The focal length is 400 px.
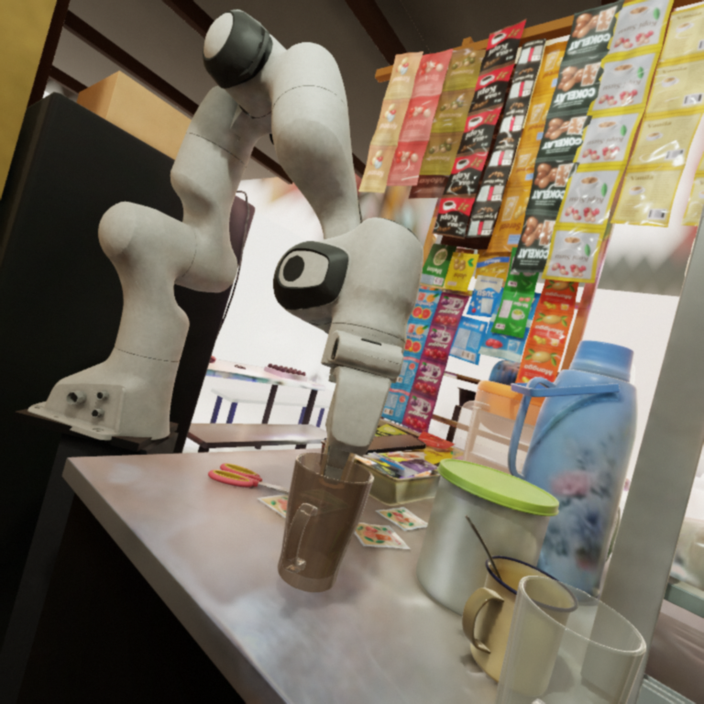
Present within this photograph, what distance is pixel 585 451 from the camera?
0.550 meters

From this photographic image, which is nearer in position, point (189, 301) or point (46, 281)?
point (46, 281)

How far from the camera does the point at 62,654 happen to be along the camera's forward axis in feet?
1.664

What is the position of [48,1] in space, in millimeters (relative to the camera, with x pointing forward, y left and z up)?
(814, 617, 712)

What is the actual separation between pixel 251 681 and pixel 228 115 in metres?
0.749

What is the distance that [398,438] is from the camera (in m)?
0.916

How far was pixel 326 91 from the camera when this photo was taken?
0.531 m

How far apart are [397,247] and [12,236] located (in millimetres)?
841

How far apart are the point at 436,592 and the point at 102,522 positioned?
39.8cm

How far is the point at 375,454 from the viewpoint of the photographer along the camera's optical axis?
804 millimetres

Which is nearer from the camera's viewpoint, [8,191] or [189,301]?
[8,191]

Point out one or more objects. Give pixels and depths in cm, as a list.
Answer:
- translucent brown mug (304, 566): 37.4 cm
- pink handled scissors (238, 478): 63.8 cm

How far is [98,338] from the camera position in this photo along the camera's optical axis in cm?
97.5

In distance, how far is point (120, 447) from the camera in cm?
66.9

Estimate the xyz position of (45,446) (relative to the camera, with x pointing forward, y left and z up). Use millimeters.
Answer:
(945, 723, -224)

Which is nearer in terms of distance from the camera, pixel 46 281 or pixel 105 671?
pixel 105 671

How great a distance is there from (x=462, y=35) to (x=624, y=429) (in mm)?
1819

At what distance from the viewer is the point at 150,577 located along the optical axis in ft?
1.302
